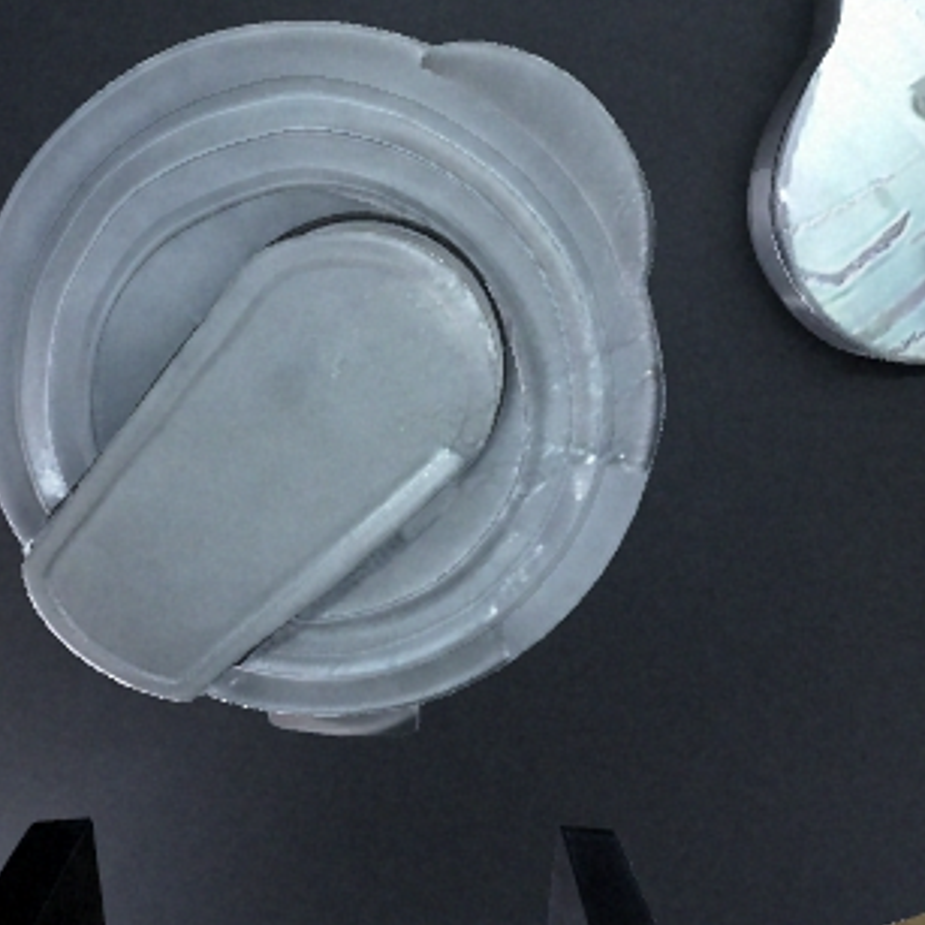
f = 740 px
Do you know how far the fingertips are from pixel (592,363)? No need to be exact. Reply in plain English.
The fingertips are 7 centimetres from pixel (592,363).

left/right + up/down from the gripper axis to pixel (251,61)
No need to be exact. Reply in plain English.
It's 1 centimetre left and 10 centimetres up in the gripper's frame.

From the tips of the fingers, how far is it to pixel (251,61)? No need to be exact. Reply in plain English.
About 10 centimetres from pixel (251,61).

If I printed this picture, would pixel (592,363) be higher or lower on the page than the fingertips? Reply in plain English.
Pixel (592,363) is higher in the picture.

